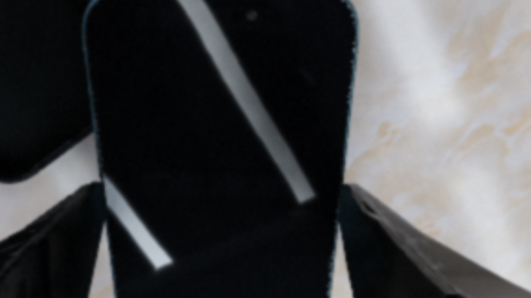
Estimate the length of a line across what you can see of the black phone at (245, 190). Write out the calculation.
Physical size ≈ 7.0 cm
Edge pixels: (101, 190), (341, 190)
Size in the image = 341 − 101 = 240 px
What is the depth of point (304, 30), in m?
0.120
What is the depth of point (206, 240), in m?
0.146
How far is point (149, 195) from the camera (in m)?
0.140
